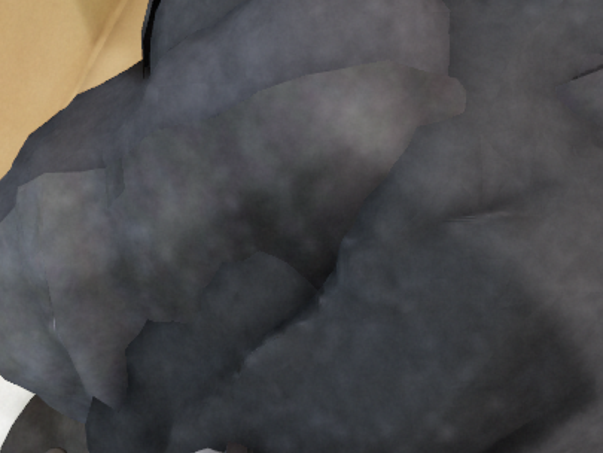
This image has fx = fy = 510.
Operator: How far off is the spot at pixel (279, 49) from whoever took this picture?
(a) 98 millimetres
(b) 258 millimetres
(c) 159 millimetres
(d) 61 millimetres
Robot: a
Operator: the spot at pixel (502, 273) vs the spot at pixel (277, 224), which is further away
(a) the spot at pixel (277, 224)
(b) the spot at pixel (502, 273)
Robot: a
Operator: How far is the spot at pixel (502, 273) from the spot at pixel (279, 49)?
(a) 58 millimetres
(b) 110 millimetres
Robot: a
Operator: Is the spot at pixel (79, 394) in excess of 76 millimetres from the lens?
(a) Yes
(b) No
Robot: a
